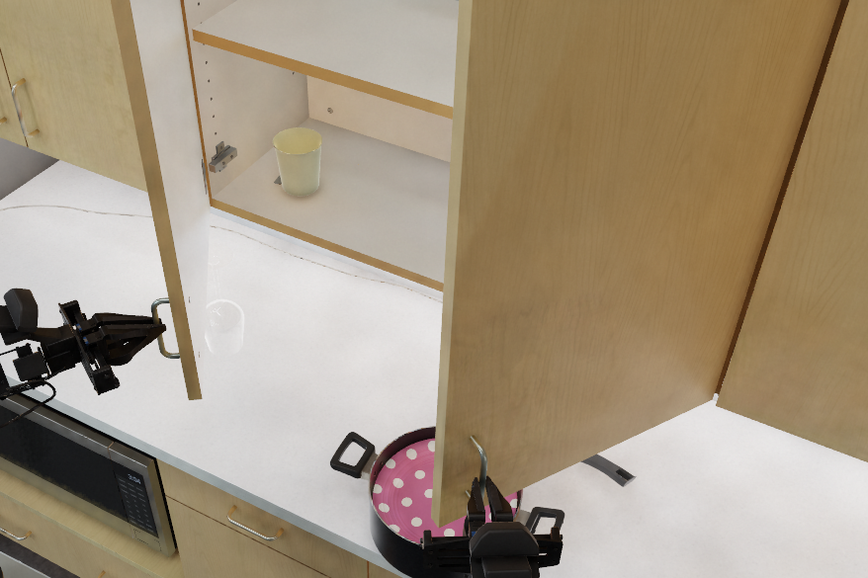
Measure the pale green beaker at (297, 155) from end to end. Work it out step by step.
Real size ≈ 11.4 cm
Opposite edges: (297, 127), (297, 195)
Size in the image = 195 − 127 = 68 px
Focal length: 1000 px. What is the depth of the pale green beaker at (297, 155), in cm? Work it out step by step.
Depth = focal length × real size / size in the image = 1000 × 11.4 / 68 = 167.6 cm
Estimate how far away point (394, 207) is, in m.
1.680
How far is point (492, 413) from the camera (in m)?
1.132
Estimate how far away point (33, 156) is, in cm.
230.4
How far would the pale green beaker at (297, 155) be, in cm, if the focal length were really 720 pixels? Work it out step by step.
Depth = focal length × real size / size in the image = 720 × 11.4 / 68 = 120.7 cm
